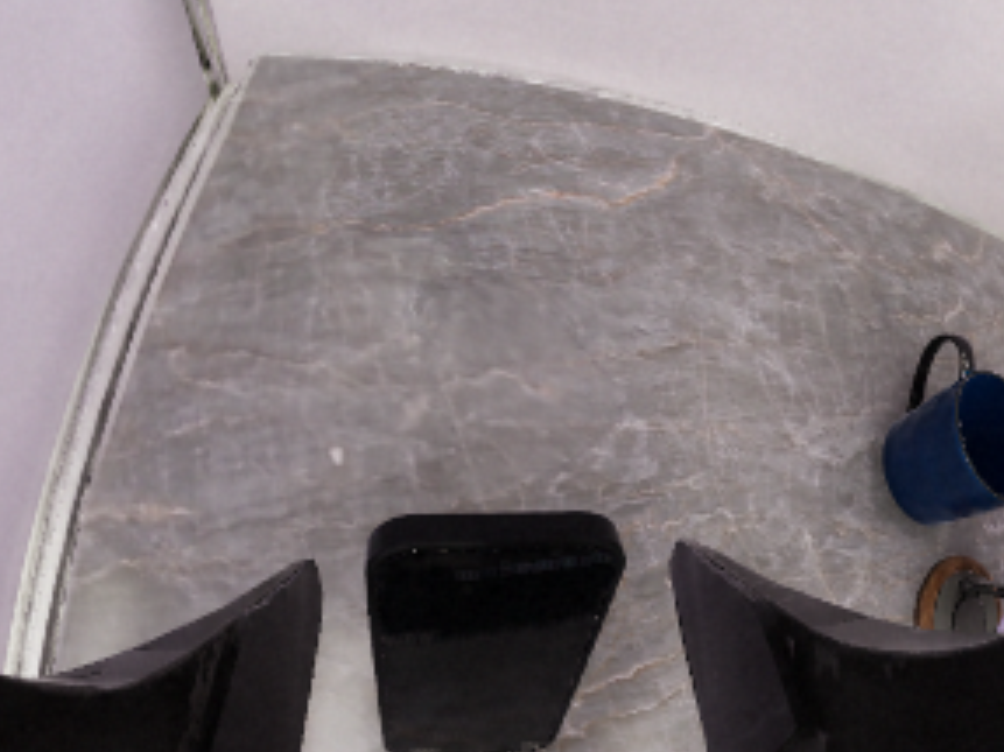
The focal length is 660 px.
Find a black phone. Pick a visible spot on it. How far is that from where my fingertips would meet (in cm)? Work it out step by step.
Where the fingertips would meet: at (490, 547), depth ≈ 14.3 cm
Black phone: at (456, 613), depth ≈ 19.7 cm
Ahead = object depth - fingertip depth = 19.7 - 14.3 = 5.4 cm
Right of the fingertips ≈ -0.9 cm
Down from the fingertips ≈ 2.7 cm
Total distance = sqrt(ahead^2 + right^2 + down^2) = sqrt(5.4^2 + (-0.9)^2 + 2.7^2) = 6.1 cm
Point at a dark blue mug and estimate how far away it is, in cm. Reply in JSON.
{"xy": [935, 480], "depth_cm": 34.0}
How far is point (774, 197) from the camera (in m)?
0.453
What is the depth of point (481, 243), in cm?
41.5
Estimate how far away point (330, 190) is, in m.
0.418
